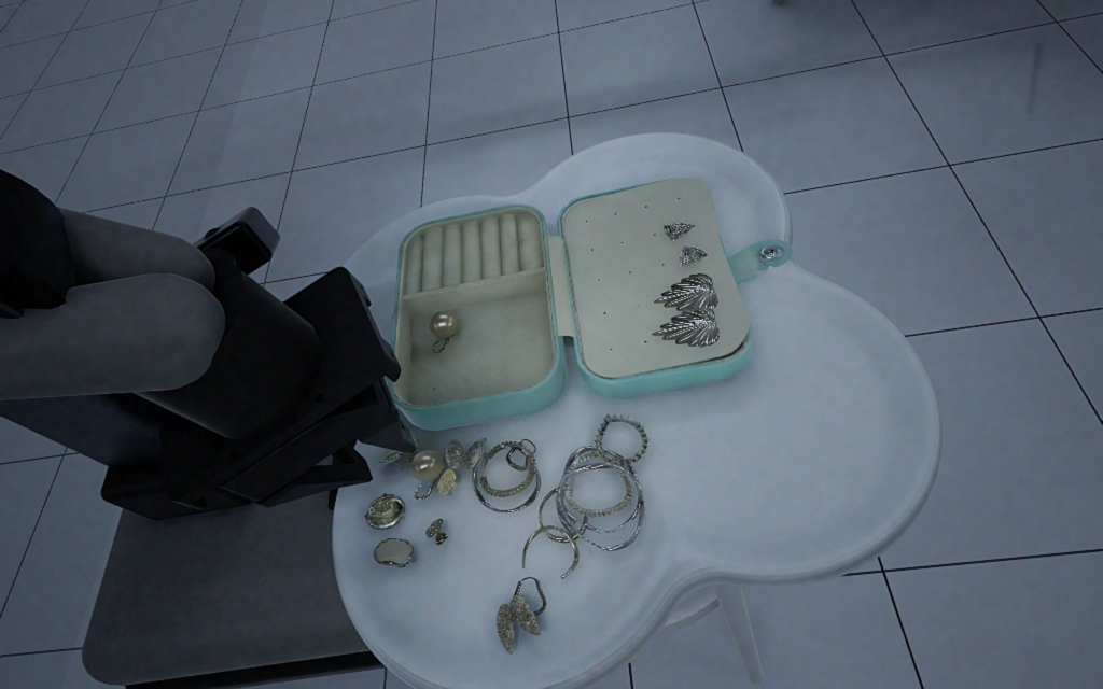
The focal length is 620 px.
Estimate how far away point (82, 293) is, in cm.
18.4
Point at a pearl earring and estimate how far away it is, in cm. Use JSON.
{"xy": [428, 462], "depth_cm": 35.9}
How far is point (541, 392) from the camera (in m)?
0.364
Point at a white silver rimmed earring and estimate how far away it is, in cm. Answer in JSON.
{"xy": [398, 550], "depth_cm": 34.2}
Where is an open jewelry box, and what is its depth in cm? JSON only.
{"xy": [479, 248], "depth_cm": 44.1}
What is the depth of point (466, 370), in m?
0.403
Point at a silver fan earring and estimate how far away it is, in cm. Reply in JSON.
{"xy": [689, 328], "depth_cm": 36.4}
